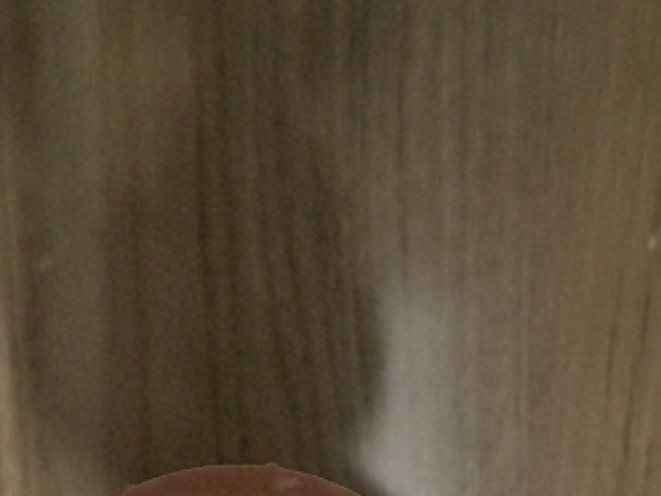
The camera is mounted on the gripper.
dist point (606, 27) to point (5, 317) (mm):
152
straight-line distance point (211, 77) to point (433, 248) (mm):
64
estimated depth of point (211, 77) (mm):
208
